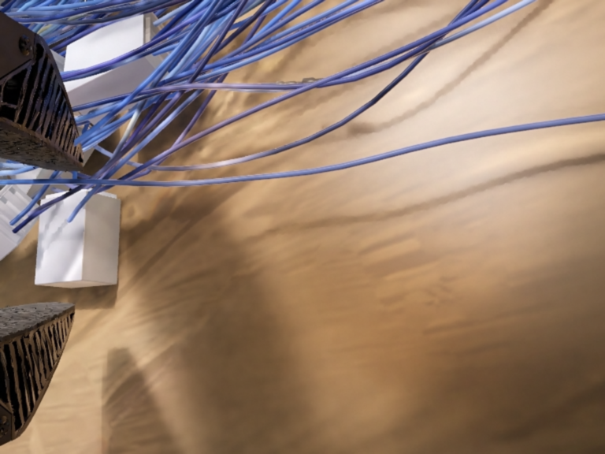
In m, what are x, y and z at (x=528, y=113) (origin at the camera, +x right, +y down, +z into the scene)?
(0.058, -0.029, 0.156)

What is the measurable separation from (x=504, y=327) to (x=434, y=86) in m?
0.068

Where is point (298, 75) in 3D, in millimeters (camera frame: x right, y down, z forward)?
(-1, -49, 195)

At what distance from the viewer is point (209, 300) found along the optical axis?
0.653 feet

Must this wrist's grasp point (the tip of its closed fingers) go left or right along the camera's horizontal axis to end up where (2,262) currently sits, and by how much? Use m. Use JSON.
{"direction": "left", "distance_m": 0.051}

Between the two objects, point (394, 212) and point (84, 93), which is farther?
point (84, 93)

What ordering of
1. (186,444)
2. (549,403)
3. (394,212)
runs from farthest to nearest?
1. (186,444)
2. (394,212)
3. (549,403)

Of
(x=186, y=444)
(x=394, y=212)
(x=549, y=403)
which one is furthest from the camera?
(x=186, y=444)

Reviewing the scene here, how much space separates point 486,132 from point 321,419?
90mm

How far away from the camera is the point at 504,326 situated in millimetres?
151

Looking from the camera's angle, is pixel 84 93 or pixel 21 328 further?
pixel 84 93

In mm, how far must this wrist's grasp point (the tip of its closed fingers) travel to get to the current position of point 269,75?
85

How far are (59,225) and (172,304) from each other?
0.170 ft

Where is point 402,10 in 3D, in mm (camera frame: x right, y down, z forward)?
(30, -64, 180)

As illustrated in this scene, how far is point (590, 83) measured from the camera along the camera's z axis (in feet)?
0.491

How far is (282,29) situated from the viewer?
202 mm

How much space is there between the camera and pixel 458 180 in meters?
0.163

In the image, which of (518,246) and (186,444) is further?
(186,444)

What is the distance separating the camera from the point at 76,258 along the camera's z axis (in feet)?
0.690

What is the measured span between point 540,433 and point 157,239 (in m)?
0.136

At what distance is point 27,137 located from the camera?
14.8 centimetres

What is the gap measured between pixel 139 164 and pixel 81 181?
0.092 feet

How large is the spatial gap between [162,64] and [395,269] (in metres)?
0.088

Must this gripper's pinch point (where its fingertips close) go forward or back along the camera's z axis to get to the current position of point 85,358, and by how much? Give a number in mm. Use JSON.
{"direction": "forward", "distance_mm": 25}

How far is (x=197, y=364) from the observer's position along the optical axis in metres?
0.198

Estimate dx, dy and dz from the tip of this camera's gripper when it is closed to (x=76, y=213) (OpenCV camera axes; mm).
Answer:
(-1, -8, 12)

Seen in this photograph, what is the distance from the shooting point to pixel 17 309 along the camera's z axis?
7.02 inches
